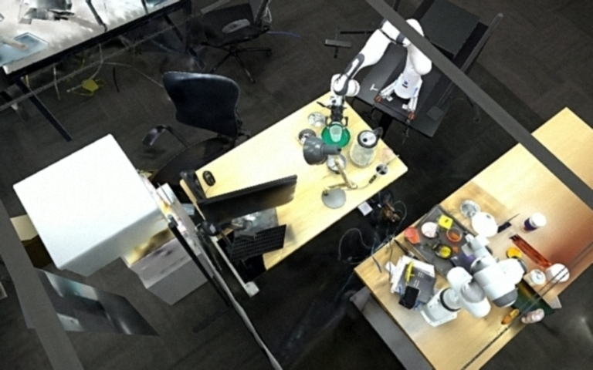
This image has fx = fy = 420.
Need the closer of the clear electric kettle @ (362, 153) and the office chair @ (242, 15) to the camera. the clear electric kettle
Ignore everything else; how wide is the clear electric kettle @ (362, 153)? 0.5 feet
depth from camera for the black computer monitor @ (263, 205) 7.3 feet
